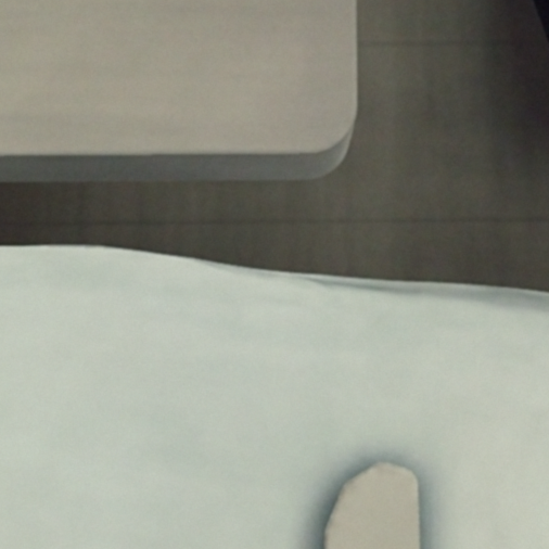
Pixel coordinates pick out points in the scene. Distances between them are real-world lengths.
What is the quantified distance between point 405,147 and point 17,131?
56.0cm

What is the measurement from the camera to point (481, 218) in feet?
2.47

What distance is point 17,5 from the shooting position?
0.27 metres

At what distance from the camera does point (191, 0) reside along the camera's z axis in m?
0.27

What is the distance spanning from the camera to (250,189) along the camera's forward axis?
2.502 ft

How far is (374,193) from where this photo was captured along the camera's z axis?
0.76 metres

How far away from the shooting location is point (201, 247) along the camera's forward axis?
755 mm

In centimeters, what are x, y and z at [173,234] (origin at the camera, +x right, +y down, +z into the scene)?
(-10.5, -4.0, 75.8)

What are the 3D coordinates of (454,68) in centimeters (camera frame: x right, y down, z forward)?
(19.1, -21.7, 77.6)

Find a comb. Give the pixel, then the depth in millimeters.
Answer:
[384, 545], 175 millimeters

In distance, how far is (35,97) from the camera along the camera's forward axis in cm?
26.2

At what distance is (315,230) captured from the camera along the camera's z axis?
755 mm
